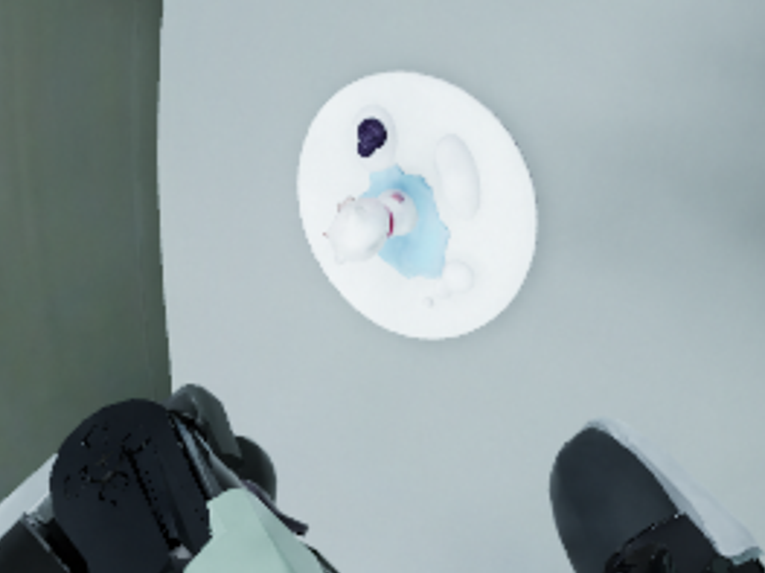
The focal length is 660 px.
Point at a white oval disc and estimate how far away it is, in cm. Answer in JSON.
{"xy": [411, 251], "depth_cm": 25.7}
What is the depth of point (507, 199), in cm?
23.5
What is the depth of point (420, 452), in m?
0.299
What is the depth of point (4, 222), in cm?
42.7
